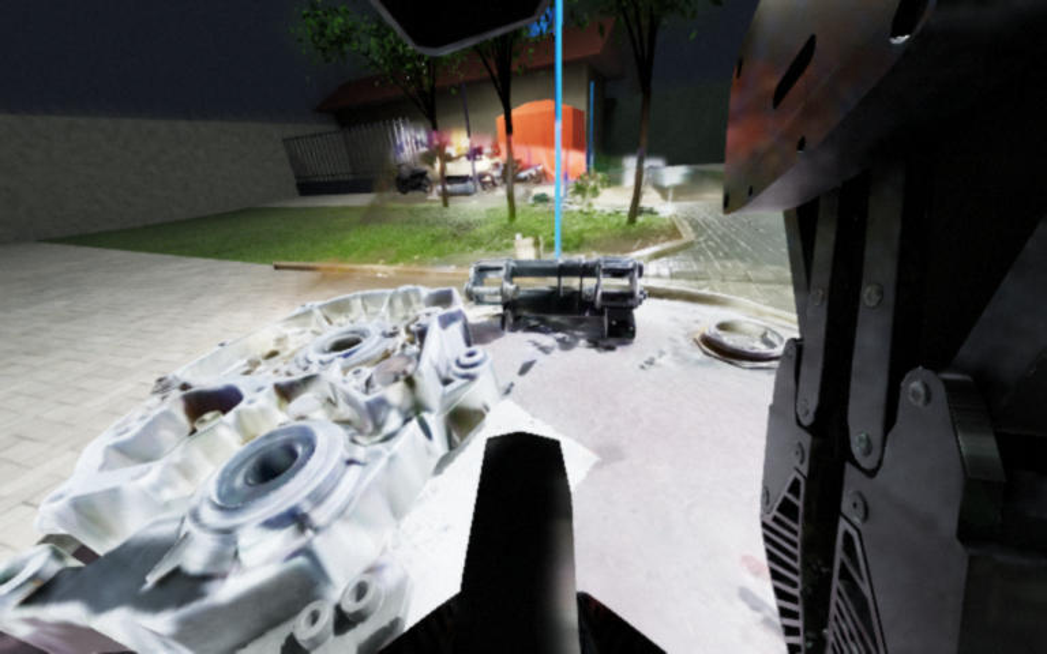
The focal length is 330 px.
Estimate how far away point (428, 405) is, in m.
0.18
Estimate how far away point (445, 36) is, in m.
0.11
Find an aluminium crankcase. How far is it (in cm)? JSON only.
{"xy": [239, 478], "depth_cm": 13.9}
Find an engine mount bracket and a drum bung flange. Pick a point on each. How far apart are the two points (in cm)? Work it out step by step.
Engine mount bracket: pixel (620, 303), depth ≈ 35.1 cm
Drum bung flange: pixel (732, 356), depth ≈ 28.8 cm
Offset across the image ≈ 9.4 cm
Depth offset = 35.1 − 28.8 = 6.3 cm
Straight-line distance = √(offset across the image² + depth offset²) = √(9.4² + 6.3²) = 11.3 cm
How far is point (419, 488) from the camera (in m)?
0.18
